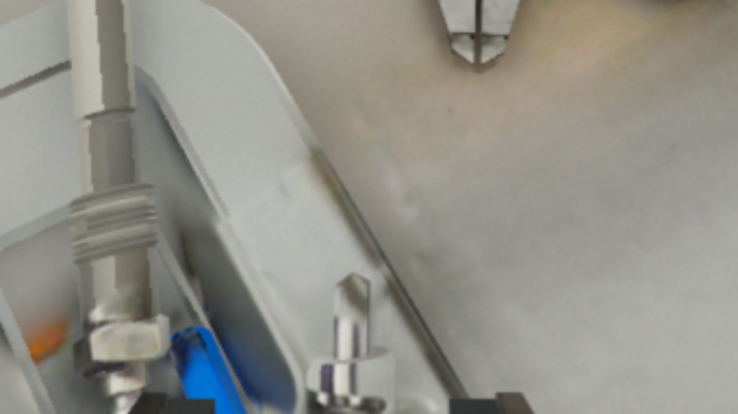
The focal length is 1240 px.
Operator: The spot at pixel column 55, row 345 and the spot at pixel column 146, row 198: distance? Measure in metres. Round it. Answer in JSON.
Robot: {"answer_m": 0.05}
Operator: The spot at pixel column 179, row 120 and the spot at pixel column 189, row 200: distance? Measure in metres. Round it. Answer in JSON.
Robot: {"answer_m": 0.02}
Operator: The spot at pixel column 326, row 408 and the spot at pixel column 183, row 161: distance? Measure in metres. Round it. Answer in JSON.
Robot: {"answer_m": 0.07}
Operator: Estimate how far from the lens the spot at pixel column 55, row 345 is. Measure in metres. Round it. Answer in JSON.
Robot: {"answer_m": 0.28}
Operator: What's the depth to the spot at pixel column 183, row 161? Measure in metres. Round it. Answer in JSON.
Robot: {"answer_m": 0.26}
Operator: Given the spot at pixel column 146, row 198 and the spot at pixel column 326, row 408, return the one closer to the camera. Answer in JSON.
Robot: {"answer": "spot at pixel column 326, row 408"}
